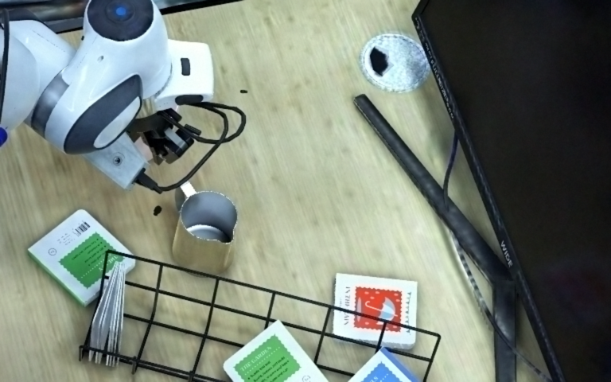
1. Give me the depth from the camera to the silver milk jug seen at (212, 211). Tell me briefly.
About 8.8 ft.
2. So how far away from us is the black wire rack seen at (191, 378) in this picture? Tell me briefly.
I'd estimate 8.3 ft.
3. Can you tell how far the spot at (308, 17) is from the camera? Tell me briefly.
I'd say 9.5 ft.
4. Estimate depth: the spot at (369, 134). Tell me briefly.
That's 9.2 ft.
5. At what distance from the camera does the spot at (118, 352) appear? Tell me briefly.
It's 8.4 ft away.
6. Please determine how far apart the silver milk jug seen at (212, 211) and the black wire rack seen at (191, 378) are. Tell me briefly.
Close to 0.8 ft.
